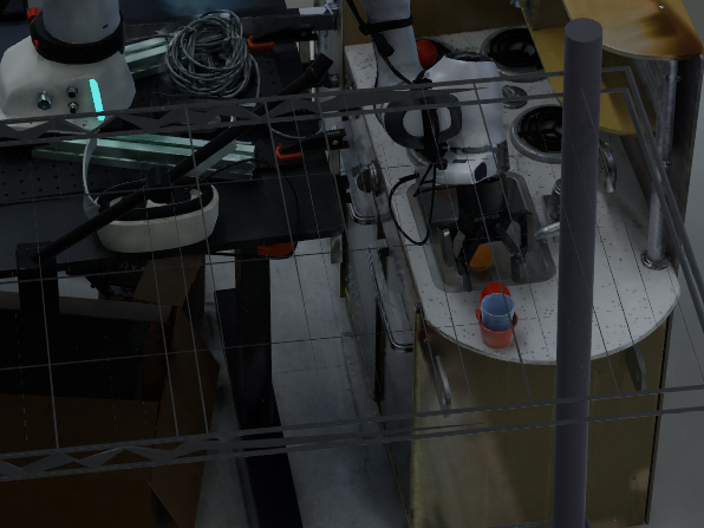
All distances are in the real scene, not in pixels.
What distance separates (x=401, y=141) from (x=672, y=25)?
0.42 metres

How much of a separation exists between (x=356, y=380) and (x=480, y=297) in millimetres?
736

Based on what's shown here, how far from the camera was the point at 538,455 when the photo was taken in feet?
15.04

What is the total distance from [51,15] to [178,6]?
1.438 ft

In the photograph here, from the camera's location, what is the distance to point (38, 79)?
13.922 feet

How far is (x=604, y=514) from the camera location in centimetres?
471.1

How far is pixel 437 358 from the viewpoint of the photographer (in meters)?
4.38

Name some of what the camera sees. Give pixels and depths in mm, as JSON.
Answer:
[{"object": "grey cable", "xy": [225, 28], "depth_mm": 4451}]

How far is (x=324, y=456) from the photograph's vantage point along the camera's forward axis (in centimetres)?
485.4

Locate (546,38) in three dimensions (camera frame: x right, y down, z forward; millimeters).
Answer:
(292, -339, 4374)

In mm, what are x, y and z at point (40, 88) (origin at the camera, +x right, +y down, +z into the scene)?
(-454, -257, 4249)

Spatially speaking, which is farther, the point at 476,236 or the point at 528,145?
the point at 528,145

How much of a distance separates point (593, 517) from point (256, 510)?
544 millimetres

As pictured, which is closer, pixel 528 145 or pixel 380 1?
pixel 380 1

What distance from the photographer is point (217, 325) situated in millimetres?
5081

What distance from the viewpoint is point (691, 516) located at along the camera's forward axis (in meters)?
4.76

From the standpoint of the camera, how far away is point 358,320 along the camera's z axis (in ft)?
16.36

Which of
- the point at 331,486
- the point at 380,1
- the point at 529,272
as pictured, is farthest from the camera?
the point at 331,486
